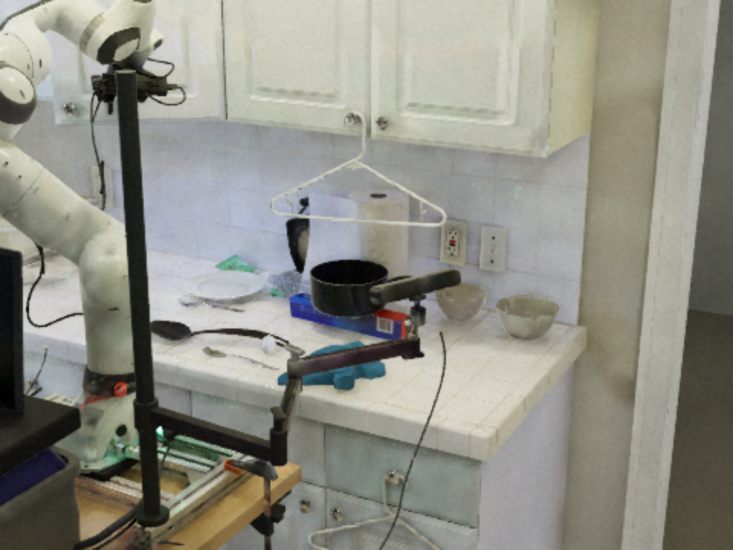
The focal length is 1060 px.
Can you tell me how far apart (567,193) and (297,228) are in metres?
0.721

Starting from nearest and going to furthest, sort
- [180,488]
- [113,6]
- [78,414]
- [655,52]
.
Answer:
[78,414] < [180,488] < [113,6] < [655,52]

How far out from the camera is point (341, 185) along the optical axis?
273.2 cm

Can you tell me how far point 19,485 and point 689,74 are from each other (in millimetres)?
1551

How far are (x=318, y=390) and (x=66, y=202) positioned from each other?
2.225 feet

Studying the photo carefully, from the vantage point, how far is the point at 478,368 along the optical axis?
2299mm

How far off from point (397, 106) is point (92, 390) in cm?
86.0

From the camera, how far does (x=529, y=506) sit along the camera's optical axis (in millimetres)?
2399

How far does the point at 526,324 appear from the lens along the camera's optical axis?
2.408m

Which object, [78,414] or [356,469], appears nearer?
[78,414]

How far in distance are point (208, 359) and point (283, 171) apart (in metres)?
0.660

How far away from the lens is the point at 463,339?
8.054 feet

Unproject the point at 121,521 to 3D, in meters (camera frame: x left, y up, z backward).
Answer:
(0.393, -0.395, -1.705)

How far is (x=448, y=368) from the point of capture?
2300 millimetres

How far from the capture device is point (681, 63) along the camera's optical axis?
7.322ft

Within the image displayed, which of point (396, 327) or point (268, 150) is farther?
point (268, 150)

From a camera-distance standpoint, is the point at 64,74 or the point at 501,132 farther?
the point at 64,74

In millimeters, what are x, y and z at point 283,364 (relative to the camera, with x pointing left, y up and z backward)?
(182, -196, -2324)

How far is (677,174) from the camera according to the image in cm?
230.5

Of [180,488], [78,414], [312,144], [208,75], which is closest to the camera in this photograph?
[78,414]

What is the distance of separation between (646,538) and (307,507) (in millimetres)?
900

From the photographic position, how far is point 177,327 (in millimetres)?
2479

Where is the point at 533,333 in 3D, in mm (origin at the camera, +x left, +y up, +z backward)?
(-384, -135, -2426)
